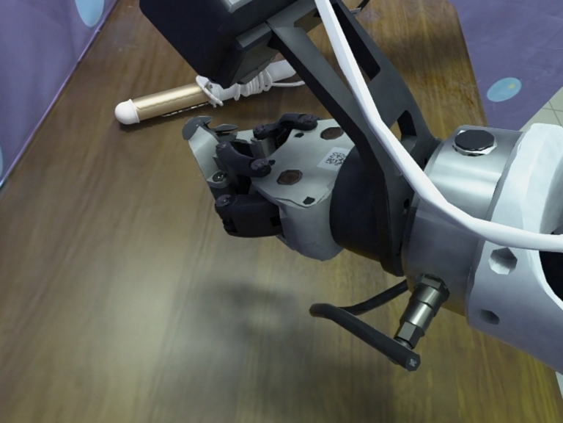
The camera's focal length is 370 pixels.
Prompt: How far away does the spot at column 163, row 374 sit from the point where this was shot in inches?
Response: Somewhere near 12.7 inches.

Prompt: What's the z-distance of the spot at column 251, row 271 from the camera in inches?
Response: 15.1 inches from the camera.

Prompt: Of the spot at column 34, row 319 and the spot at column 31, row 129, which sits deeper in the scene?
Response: My answer is the spot at column 31, row 129.

